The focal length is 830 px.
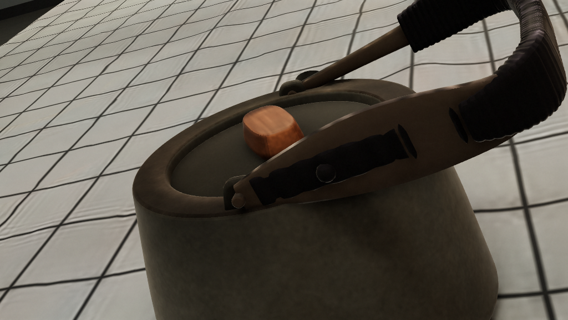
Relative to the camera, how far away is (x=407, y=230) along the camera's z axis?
0.624 ft

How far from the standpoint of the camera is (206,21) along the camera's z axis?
2.109 ft

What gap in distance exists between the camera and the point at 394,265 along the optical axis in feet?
0.618

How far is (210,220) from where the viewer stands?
7.30 inches

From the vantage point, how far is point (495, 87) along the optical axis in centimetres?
16.0

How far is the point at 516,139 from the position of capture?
0.306m

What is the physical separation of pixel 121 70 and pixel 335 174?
42.8cm

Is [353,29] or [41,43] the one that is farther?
[41,43]

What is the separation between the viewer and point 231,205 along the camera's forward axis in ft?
0.605

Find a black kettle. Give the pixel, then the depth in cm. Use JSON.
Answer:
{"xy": [391, 225], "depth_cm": 18.8}

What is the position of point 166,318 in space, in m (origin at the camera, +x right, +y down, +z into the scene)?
(-0.030, 0.040, 0.209)

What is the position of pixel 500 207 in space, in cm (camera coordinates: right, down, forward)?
(6.9, 1.5, 26.5)

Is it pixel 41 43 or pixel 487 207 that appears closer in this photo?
pixel 487 207

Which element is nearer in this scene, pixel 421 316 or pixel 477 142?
pixel 477 142

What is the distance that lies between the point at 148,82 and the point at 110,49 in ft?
0.449

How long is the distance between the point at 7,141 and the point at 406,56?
247 mm

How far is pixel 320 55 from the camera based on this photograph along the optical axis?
1.543 ft

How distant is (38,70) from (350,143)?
533 millimetres
